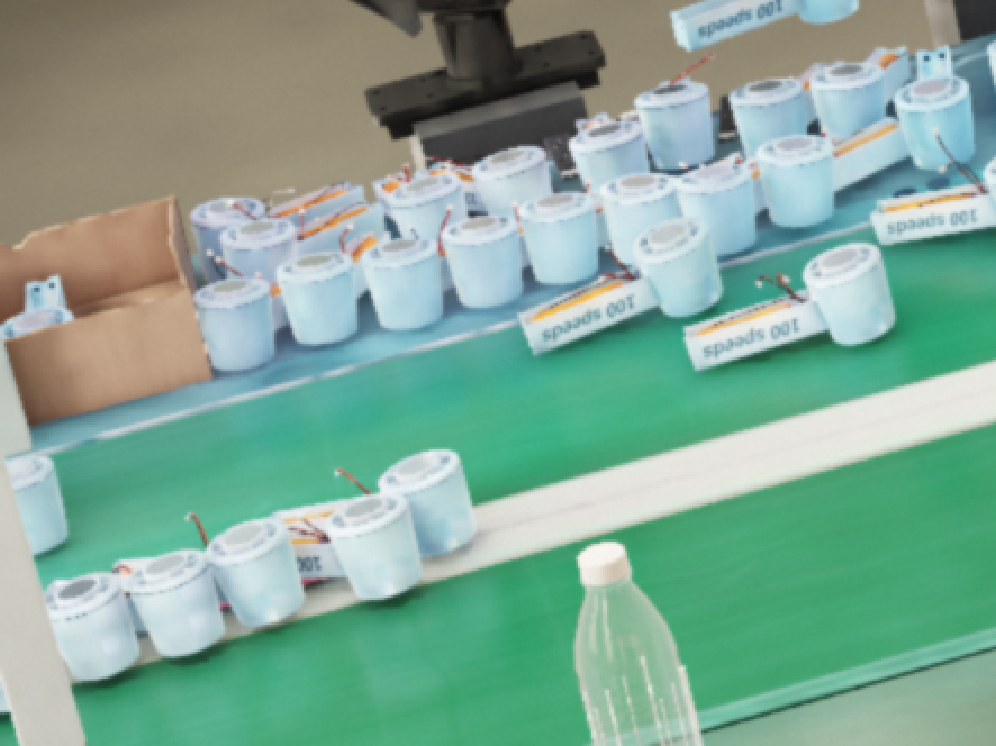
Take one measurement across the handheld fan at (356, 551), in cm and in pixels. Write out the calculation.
Physical size ≈ 6.9 cm
Edges: (344, 505), (369, 599)
Size in the image = √((369 - 344)² + (599 - 505)²) = 97 px
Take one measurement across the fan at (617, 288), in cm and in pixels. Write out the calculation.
Physical size ≈ 15.5 cm
Edges: (519, 321), (714, 256)
Size in the image = √((714 - 519)² + (321 - 256)²) = 206 px
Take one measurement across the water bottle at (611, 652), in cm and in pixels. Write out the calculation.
Physical size ≈ 6.2 cm
Edges: (576, 661), (674, 638)
Size in the image = √((674 - 576)² + (661 - 638)²) = 101 px
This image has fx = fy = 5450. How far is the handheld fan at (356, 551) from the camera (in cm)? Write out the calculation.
Distance = focal length · physical size / size in the image = 5450 · 6.9 / 97 = 387.7 cm
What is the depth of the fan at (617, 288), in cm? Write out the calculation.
Distance = focal length · physical size / size in the image = 5450 · 15.5 / 206 = 410.1 cm
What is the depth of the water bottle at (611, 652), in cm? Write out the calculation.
Distance = focal length · physical size / size in the image = 5450 · 6.2 / 101 = 334.6 cm
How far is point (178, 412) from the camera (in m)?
4.100
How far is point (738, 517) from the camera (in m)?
3.759
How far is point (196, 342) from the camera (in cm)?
412.7
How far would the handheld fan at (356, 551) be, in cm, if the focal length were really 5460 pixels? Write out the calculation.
Distance = focal length · physical size / size in the image = 5460 · 6.9 / 97 = 388.4 cm
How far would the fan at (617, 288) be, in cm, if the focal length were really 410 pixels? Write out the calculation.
Distance = focal length · physical size / size in the image = 410 · 15.5 / 206 = 30.8 cm
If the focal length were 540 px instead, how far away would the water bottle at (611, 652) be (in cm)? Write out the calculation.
Distance = focal length · physical size / size in the image = 540 · 6.2 / 101 = 33.1 cm
